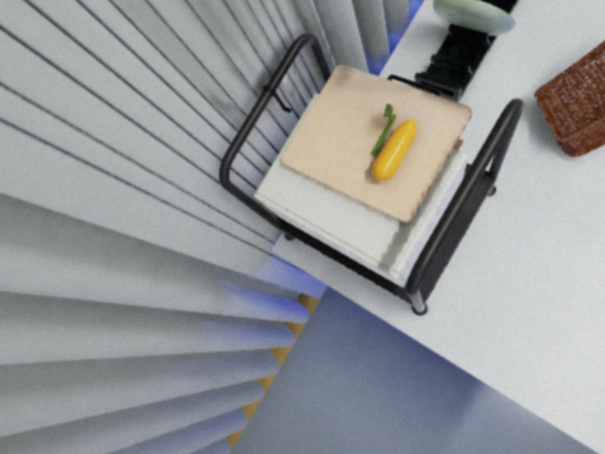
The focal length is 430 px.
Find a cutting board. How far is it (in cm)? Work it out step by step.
Position in the image: (359, 116)
Opposite edges: (315, 102), (440, 170)
Size in pixels = sqrt((440 - 315)**2 + (170 - 102)**2) = 142 px
Actual size ~ 27.2 cm
Depth = focal length * actual size / size in pixels = 430 * 27.2 / 142 = 82.4 cm
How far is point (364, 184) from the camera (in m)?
0.78
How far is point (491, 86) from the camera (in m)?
1.08
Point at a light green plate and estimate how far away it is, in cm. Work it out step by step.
Position in the image: (456, 9)
Opposite edges: (433, 3), (515, 26)
Size in pixels = sqrt((515 - 433)**2 + (26 - 3)**2) = 85 px
Actual size ~ 18.8 cm
Depth = focal length * actual size / size in pixels = 430 * 18.8 / 85 = 95.1 cm
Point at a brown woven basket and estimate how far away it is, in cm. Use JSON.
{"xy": [597, 131], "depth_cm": 87.9}
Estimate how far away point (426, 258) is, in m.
0.60
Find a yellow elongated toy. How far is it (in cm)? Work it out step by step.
Position in the image: (395, 157)
Opposite edges: (377, 179), (413, 119)
Size in pixels = sqrt((413 - 377)**2 + (179 - 119)**2) = 70 px
Actual size ~ 12.3 cm
Depth = focal length * actual size / size in pixels = 430 * 12.3 / 70 = 75.6 cm
